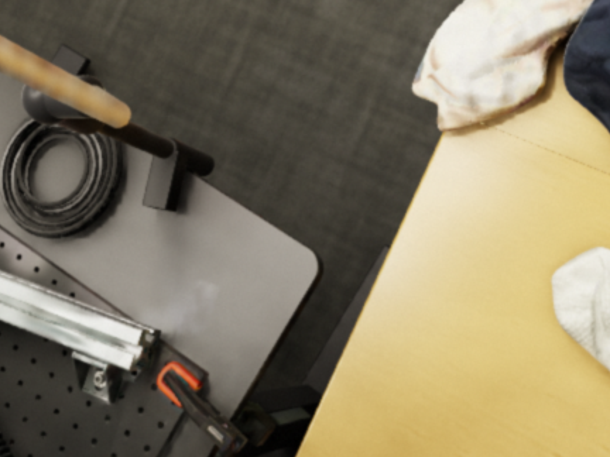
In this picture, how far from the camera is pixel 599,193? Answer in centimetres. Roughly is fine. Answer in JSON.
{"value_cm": 84}
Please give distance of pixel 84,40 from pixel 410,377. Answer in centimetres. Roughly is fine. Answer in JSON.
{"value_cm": 129}
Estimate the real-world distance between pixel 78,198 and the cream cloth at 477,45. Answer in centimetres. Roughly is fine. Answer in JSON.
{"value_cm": 43}
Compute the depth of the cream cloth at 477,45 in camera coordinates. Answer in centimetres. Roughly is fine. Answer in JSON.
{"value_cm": 85}
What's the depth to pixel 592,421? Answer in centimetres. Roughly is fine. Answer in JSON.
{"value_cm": 83}
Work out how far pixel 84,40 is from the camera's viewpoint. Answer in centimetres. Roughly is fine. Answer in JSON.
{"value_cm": 192}
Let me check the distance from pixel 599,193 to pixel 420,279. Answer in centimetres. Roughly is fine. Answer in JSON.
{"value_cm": 18}
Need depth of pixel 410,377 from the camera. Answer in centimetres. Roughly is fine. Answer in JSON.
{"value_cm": 88}
